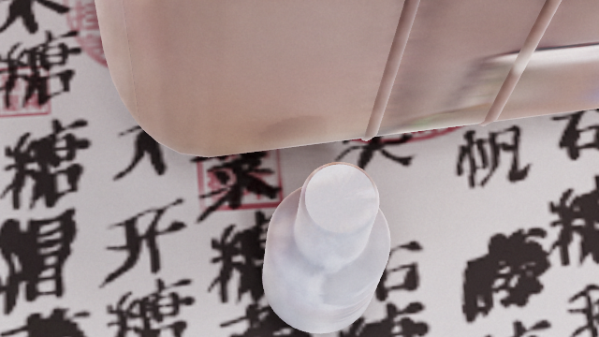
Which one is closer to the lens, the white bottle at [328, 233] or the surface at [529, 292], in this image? white bottle at [328, 233]
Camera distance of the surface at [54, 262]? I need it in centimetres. 48.3
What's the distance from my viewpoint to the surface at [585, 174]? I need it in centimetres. 49.6
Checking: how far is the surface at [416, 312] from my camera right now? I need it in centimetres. 48.3
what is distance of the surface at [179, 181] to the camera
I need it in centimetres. 49.0
